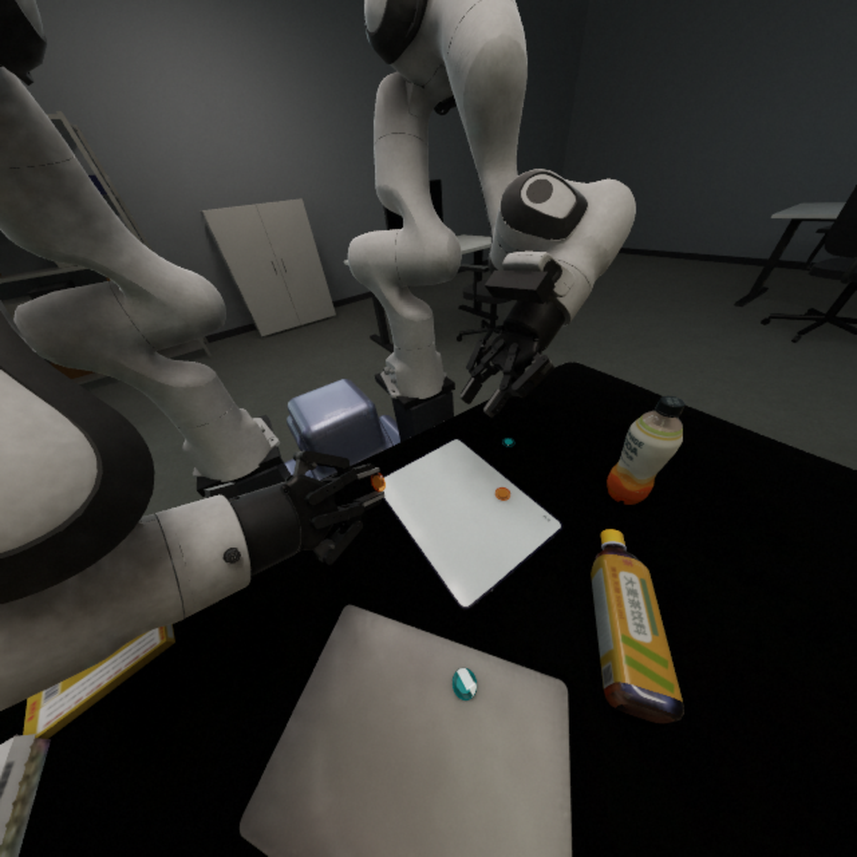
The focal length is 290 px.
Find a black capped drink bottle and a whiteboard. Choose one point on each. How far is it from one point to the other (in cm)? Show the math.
Black capped drink bottle: at (639, 459), depth ≈ 45.0 cm
Whiteboard: at (478, 544), depth ≈ 48.8 cm
Offset in the image plane ≈ 28.2 cm
Depth offset = 48.8 - 45.0 = 3.8 cm
Straight-line distance = sqrt(offset in the image plane^2 + depth offset^2) = sqrt(28.2^2 + 3.8^2) = 28.5 cm
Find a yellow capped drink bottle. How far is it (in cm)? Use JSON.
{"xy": [632, 674], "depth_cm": 30.5}
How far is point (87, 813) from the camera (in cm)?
30.7
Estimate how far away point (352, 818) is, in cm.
28.0
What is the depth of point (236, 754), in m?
0.33
